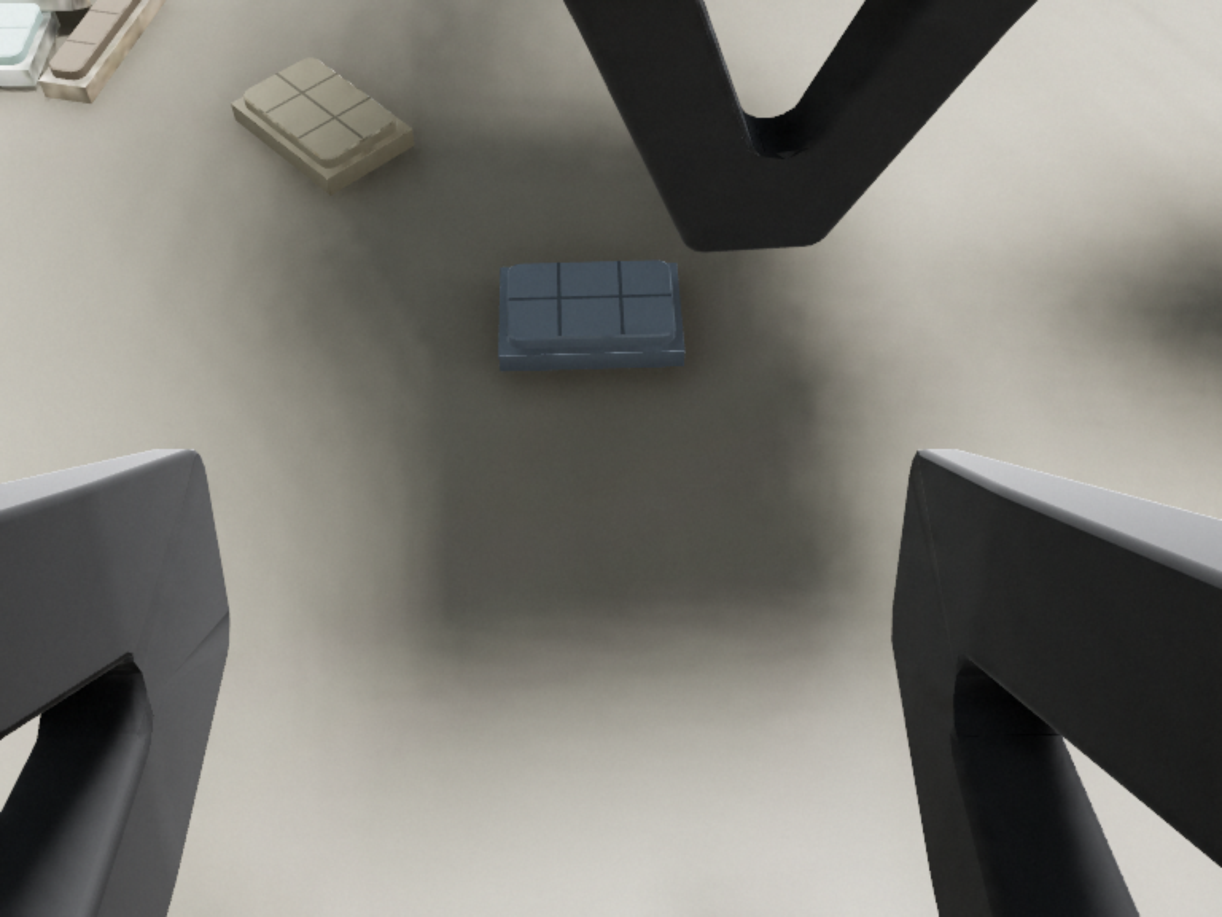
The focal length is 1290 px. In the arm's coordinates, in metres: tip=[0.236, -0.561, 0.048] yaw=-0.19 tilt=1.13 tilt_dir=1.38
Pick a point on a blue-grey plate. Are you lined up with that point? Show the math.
Blue-grey plate: pixel (543, 308)
Going straight down, the gripper lands at: (578, 848)
Error right in the image ~ -0.005 m
Error up in the image ~ 0.068 m
Image right, in the arm's axes = (cos(yaw), sin(yaw)) = (cos(-0.19), sin(-0.19)) = (0.982, -0.189)
Image up, in the arm's axes = (-sin(yaw), cos(yaw)) = (0.189, 0.982)
Move = error right * image right + error up * image up = -0.005 * (0.982, -0.189) + 0.068 * (0.189, 0.982) = (0.008, 0.068) m
New position = tip + move = (0.236, -0.561) + (0.008, 0.068) = (0.244, -0.493) m
Distance to move = sqrt(0.008**2 + 0.068**2) = 0.068 m
Lined up (within 0.02 m)? 0.068 >= 0.02, so no
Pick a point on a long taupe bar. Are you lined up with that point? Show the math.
Long taupe bar: pixel (67, 75)
Going straight down, the gripper lands at: (578, 848)
Error right in the image ~ -0.080 m
Error up in the image ~ 0.118 m
Image right, in the arm's axes = (cos(yaw), sin(yaw)) = (cos(-0.19), sin(-0.19)) = (0.982, -0.189)
Image up, in the arm's axes = (-sin(yaw), cos(yaw)) = (0.189, 0.982)
Move = error right * image right + error up * image up = -0.080 * (0.982, -0.189) + 0.118 * (0.189, 0.982) = (-0.056, 0.131) m
New position = tip + move = (0.236, -0.561) + (-0.056, 0.131) = (0.180, -0.430) m
Distance to move = sqrt((-0.056)**2 + 0.131**2) = 0.142 m
Lined up (within 0.02 m)? 0.142 >= 0.02, so no
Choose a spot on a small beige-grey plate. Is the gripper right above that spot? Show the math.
Small beige-grey plate: pixel (288, 102)
Going straight down, the gripper lands at: (578, 848)
Error right in the image ~ -0.045 m
Error up in the image ~ 0.111 m
Image right, in the arm's axes = (cos(yaw), sin(yaw)) = (cos(-0.19), sin(-0.19)) = (0.982, -0.189)
Image up, in the arm's axes = (-sin(yaw), cos(yaw)) = (0.189, 0.982)
Move = error right * image right + error up * image up = -0.045 * (0.982, -0.189) + 0.111 * (0.189, 0.982) = (-0.023, 0.118) m
New position = tip + move = (0.236, -0.561) + (-0.023, 0.118) = (0.213, -0.443) m
Distance to move = sqrt((-0.023)**2 + 0.118**2) = 0.120 m
Lined up (within 0.02 m)? 0.120 >= 0.02, so no
